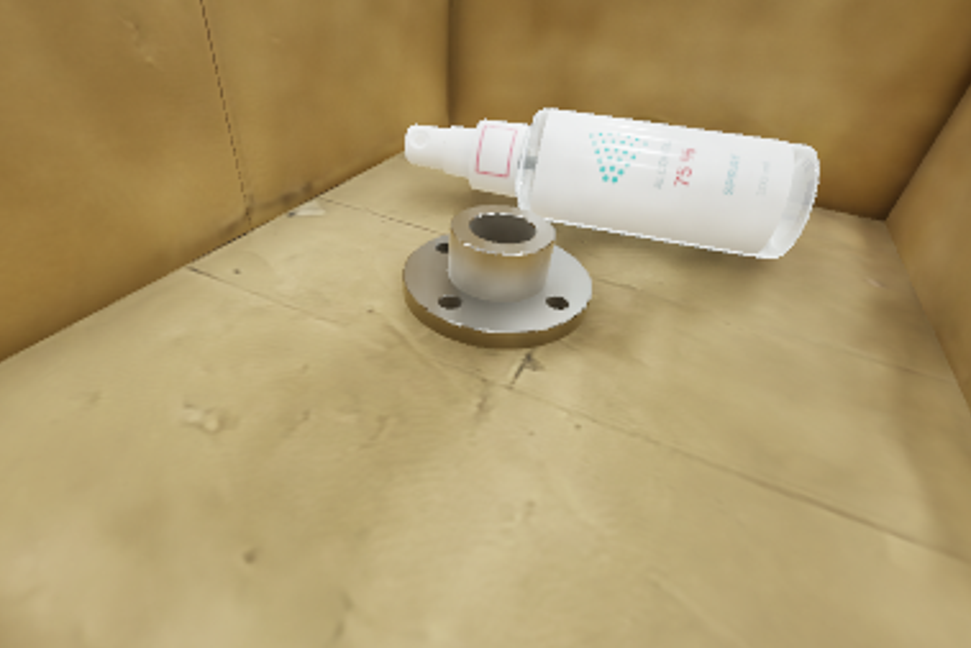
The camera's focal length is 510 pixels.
**Distance of the metal flange from the lens? Round it.**
around 14cm

**Is the metal flange more than 8cm in width?**
no

**Can I get the width of the spray bottle at <731, 172>? Round it.**
around 4cm

**Quick one: depth of the spray bottle at <731, 172>? Round it.**
around 16cm

**Please compute the straight-line distance between the spray bottle at <731, 172> and the metal flange at <505, 303>. Round it.**
around 9cm

**Longest side of the spray bottle at <731, 172> — how long? Round it.**
around 9cm

